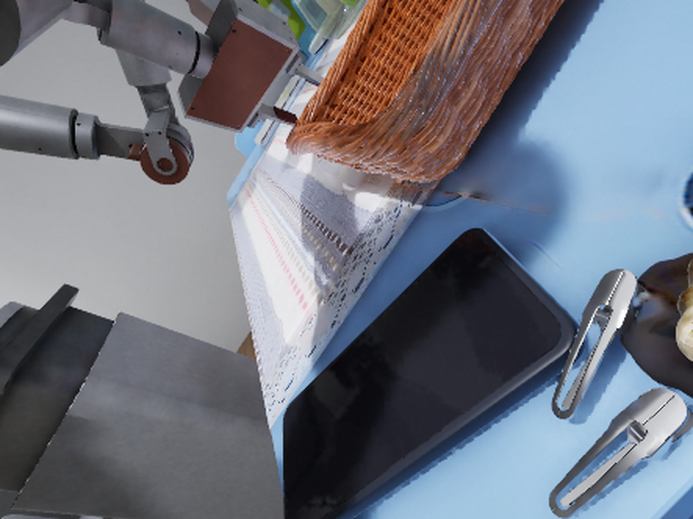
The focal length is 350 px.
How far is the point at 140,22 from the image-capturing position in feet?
1.170

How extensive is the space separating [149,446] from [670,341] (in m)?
0.377

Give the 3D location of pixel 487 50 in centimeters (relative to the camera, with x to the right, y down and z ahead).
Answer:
(6.8, -9.9, 17.1)

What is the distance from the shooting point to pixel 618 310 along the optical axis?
94mm

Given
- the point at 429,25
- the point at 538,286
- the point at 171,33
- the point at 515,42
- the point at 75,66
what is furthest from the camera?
the point at 75,66

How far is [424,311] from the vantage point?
0.522 ft

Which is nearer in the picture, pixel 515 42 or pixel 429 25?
pixel 515 42

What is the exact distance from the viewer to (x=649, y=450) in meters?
0.081

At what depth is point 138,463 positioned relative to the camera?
31.8cm

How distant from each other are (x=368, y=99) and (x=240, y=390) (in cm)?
32.8

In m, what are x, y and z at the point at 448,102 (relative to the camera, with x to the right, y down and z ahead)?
(0.049, -0.075, 0.171)

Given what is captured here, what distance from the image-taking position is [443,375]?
0.134m

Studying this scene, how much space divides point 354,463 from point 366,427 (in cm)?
1.5

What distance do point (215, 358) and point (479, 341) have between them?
366 mm

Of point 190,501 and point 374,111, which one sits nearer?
point 374,111

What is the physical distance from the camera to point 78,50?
1829 mm

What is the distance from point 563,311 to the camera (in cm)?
11.1
